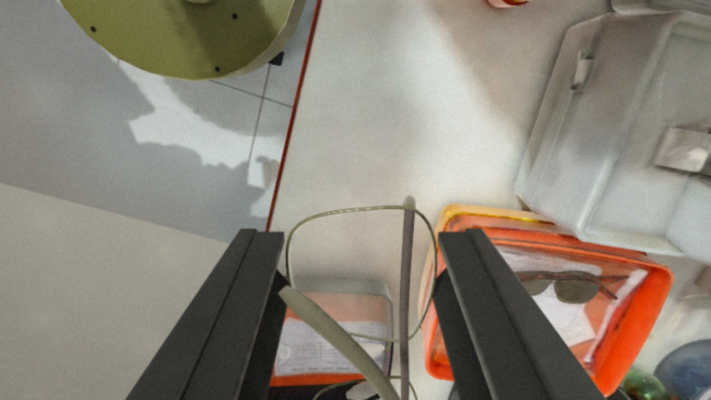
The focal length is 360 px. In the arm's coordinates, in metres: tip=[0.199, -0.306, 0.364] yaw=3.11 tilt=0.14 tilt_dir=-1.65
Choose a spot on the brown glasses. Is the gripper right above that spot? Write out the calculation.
Brown glasses: at (588, 291)
Where the gripper would land: (354, 116)
Offset right in the image ≈ 0.257 m
Offset up in the image ≈ -0.177 m
Image right, in the arm's axes = (cos(yaw), sin(yaw)) = (cos(3.11), sin(3.11)) = (-1.000, 0.032)
Image up, in the arm's axes = (-sin(yaw), cos(yaw)) = (-0.032, -1.000)
Move = offset right × image right + offset up × image up = 0.257 × (-1.000, 0.032) + (-0.177) × (-0.032, -1.000) = (-0.251, 0.185) m
Goal = tip + move = (0.199, -0.306) + (-0.251, 0.185) = (-0.052, -0.121) m
Distance to move = √((-0.251)² + 0.185²) = 0.312 m
Lined up (within 0.02 m)? 0.312 ≥ 0.02, so no
